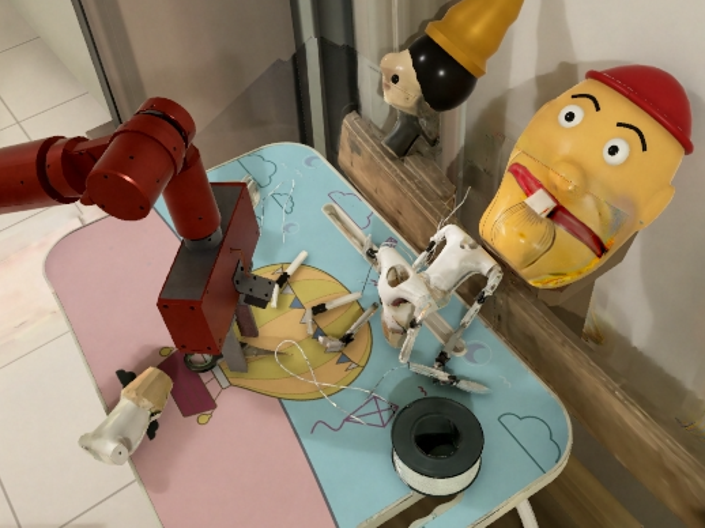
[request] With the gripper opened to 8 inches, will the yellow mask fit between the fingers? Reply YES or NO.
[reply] YES.
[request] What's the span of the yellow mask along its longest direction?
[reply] Estimated 9.8 inches.
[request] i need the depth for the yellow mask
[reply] That's 31.5 inches.
